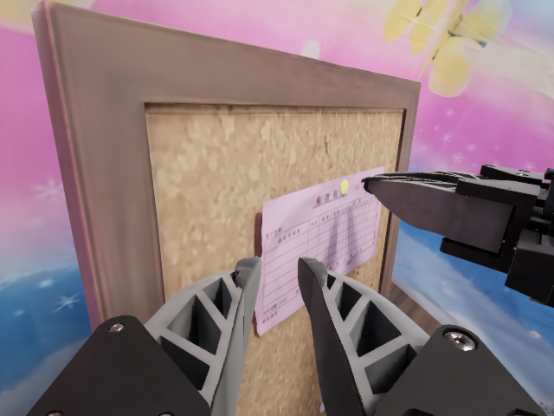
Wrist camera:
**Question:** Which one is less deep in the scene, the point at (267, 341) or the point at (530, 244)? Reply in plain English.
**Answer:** Looks like the point at (530, 244).

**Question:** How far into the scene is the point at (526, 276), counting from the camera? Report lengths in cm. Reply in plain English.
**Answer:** Roughly 10.8 centimetres.

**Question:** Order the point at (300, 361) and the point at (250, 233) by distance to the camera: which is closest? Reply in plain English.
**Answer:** The point at (250, 233) is nearer the lens.

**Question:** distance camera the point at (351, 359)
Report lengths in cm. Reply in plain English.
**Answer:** Its depth is about 6.1 centimetres.

